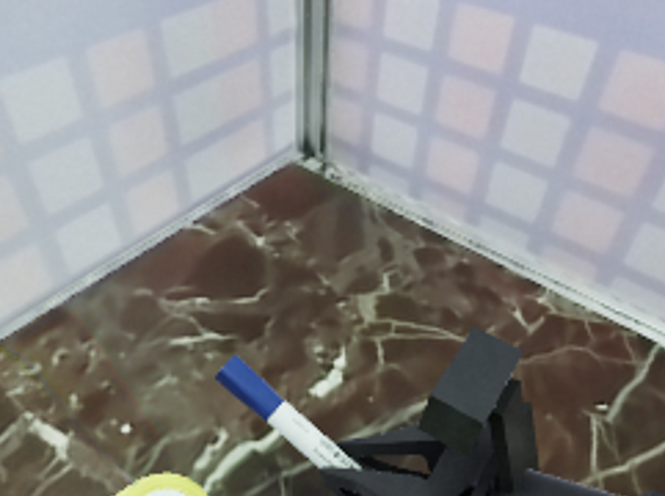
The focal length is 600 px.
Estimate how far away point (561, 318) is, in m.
0.539
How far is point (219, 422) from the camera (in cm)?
45.3
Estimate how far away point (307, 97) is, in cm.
71.5
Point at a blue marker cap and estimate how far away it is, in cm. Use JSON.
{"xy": [269, 403], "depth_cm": 34.4}
